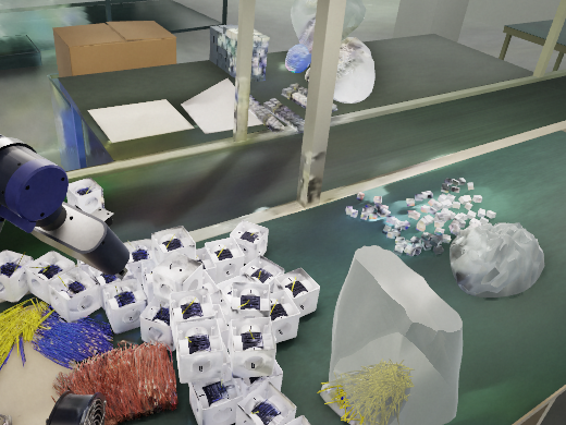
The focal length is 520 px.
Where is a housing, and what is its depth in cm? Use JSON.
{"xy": [199, 352], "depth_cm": 91.0}
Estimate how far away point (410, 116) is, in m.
2.27
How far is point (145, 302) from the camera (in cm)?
109.0
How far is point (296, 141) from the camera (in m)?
1.97
